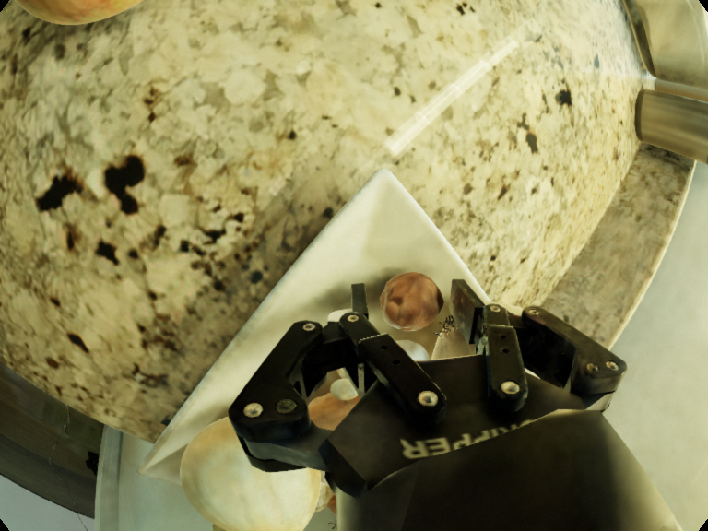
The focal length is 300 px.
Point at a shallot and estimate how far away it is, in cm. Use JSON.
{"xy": [421, 302], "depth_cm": 15.4}
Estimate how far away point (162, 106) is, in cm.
10.0
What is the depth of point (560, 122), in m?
0.20
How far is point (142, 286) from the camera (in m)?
0.13
